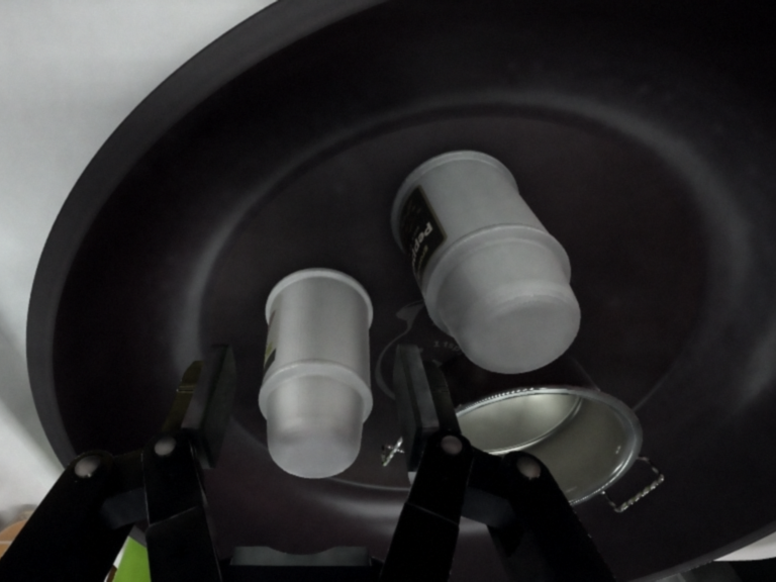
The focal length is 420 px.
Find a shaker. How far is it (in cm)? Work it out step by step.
Location: (468, 252)
Opposite edges: (426, 305), (541, 224)
Apparent size = √((541 - 426)² + (305 - 224)²) = 141 px
Physical size ≈ 3.6 cm
Depth = focal length × physical size / apparent size = 420 × 3.6 / 141 = 10.7 cm
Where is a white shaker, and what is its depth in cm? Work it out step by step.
Location: (301, 312)
Opposite edges: (315, 268), (315, 477)
Apparent size = 477 - 268 = 209 px
Physical size ≈ 7.8 cm
Depth = focal length × physical size / apparent size = 420 × 7.8 / 209 = 15.7 cm
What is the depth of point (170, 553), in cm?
8.5
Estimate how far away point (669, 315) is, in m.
0.186
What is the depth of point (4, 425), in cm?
19.7
